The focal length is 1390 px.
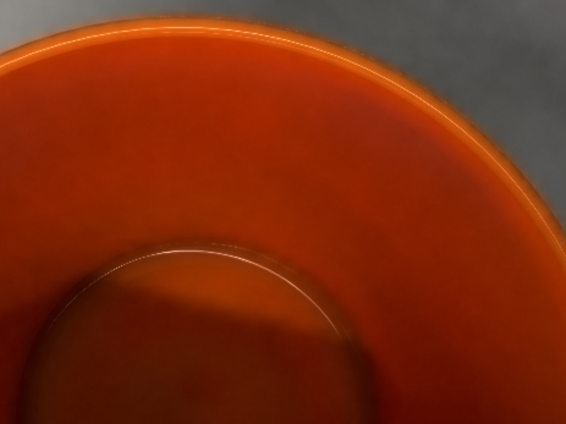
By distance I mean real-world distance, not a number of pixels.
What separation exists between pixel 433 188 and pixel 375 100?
0.047 ft

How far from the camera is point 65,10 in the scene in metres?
0.21

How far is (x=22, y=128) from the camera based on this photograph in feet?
0.44

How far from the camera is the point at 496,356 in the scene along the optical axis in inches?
5.72

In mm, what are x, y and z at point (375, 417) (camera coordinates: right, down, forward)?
(13, 29, 197)

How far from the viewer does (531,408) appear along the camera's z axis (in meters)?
0.14

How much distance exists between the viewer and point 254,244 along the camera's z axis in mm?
198

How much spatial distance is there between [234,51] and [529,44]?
10.3 centimetres

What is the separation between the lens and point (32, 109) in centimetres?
13.1

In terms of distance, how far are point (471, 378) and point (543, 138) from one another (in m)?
0.08

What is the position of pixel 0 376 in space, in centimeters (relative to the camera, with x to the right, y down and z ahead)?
(-3.8, 2.2, 18.6)

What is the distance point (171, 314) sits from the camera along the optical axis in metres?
0.20

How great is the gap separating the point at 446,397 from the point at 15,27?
8.9cm

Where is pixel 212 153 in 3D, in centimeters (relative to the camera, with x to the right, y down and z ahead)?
(-0.8, -0.7, 15.7)

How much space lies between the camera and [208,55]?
0.412 ft

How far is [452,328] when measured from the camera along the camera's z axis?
6.18 inches
